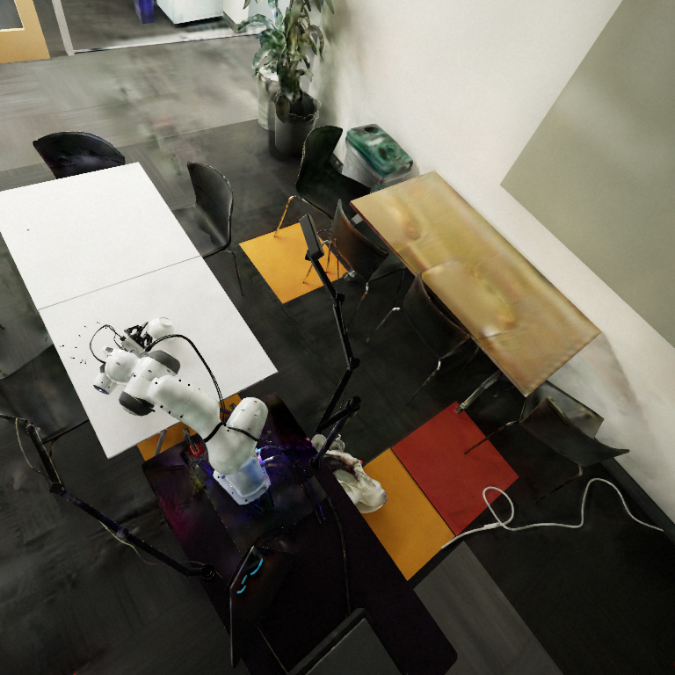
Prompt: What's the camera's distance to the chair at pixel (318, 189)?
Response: About 3.18 m

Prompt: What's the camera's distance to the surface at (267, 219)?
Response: About 3.49 m

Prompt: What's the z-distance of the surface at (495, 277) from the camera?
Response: About 2.66 m

